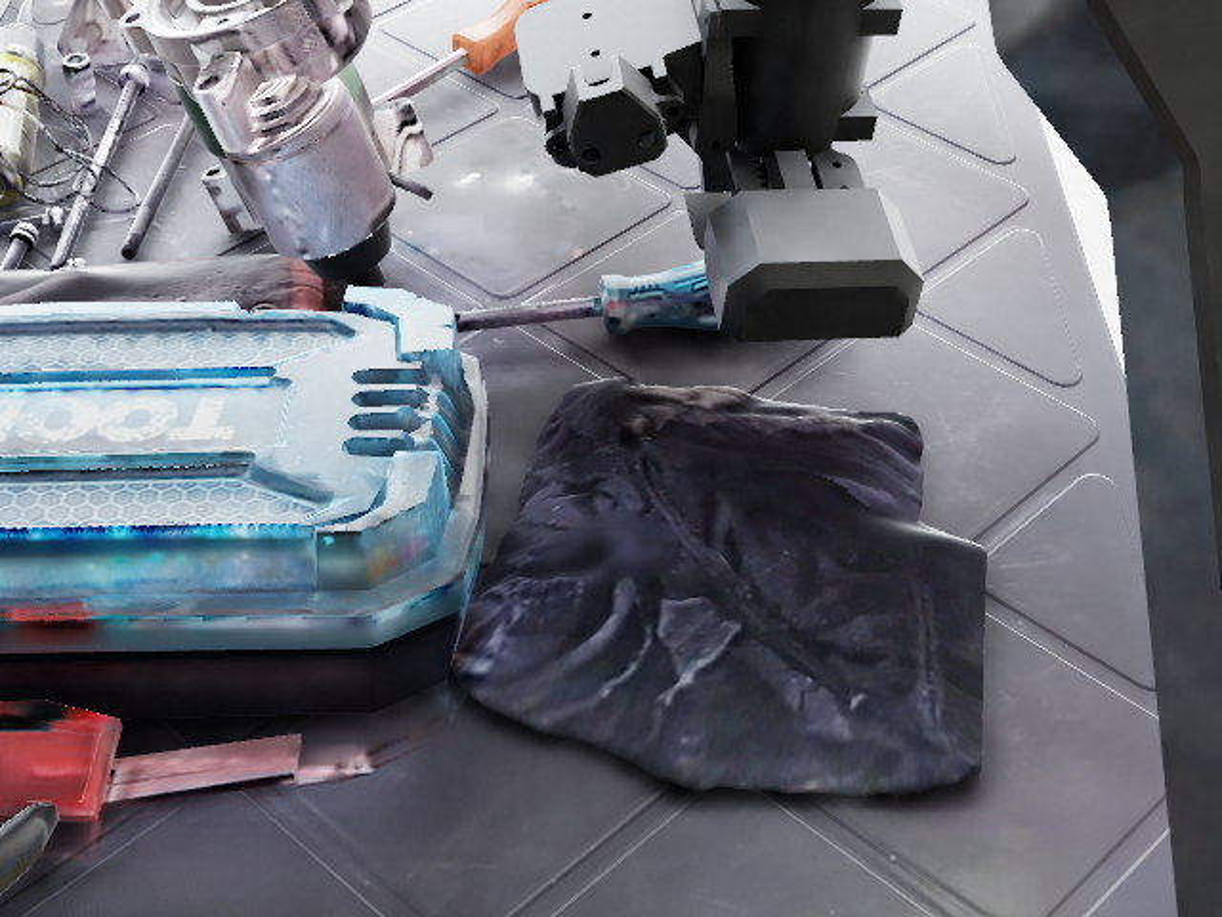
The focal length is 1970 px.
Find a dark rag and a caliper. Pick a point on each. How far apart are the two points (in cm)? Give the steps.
Dark rag: pixel (713, 604), depth ≈ 59.5 cm
Caliper: pixel (207, 765), depth ≈ 56.1 cm
Gap across the image ≈ 15.2 cm
Depth gap = 59.5 − 56.1 = 3.4 cm
Distance = √(gap across the image² + depth gap²) = √(15.2² + 3.4²) = 15.6 cm
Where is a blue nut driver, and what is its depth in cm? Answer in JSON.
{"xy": [638, 298], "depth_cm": 70.7}
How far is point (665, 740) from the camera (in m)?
0.56
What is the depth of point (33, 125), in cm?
80.2
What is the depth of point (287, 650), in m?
0.55
